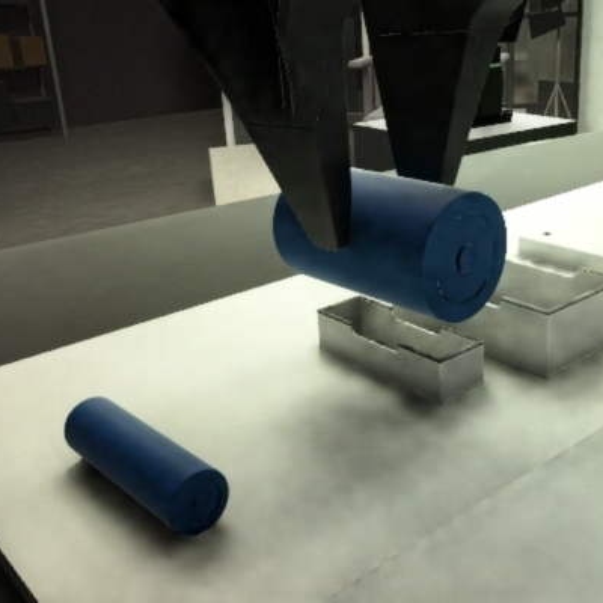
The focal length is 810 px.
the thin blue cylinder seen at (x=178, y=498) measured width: 1.5 cm.
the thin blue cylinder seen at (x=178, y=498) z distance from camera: 16.7 cm.
